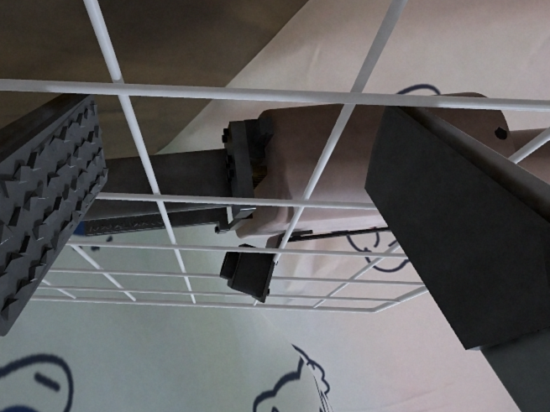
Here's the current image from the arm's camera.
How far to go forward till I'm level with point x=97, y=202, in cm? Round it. Something like 4 centimetres.
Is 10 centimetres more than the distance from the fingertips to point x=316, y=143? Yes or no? yes
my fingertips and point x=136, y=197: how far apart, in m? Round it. Something like 0.04 metres.
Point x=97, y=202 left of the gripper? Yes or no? yes
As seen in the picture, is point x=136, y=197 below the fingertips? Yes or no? Yes.
